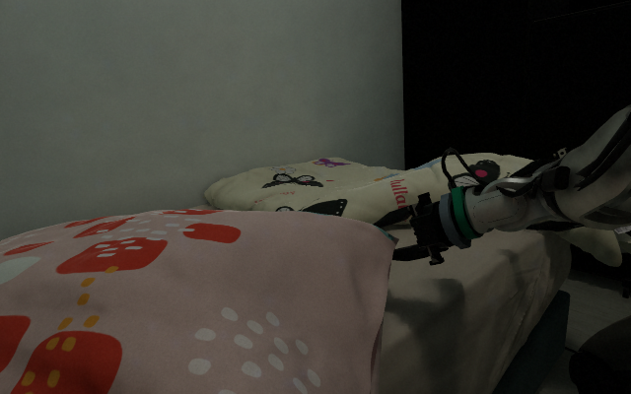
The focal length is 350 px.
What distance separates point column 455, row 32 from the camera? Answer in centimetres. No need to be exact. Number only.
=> 149
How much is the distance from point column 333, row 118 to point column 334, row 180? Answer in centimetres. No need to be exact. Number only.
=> 47
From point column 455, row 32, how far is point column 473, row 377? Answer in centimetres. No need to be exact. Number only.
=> 141
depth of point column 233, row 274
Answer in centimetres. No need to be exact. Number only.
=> 30
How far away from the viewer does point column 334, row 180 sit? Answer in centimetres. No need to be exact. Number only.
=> 114
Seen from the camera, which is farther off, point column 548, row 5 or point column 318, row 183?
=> point column 548, row 5
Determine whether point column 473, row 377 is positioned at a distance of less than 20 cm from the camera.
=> no
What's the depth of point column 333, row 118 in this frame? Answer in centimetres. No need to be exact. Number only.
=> 151
